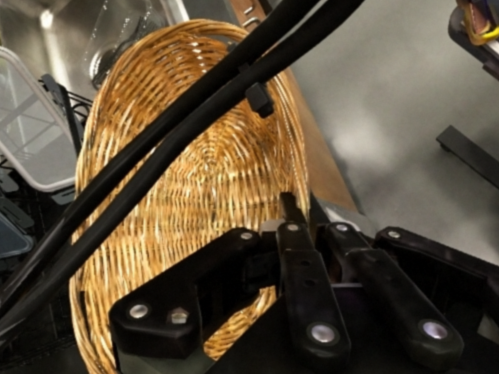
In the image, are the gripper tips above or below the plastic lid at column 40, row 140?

below

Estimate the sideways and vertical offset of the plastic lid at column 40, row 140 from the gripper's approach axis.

10.9 inches to the left; 1.2 inches down

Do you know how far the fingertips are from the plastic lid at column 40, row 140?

about 15.7 inches

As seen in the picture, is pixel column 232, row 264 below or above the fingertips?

below

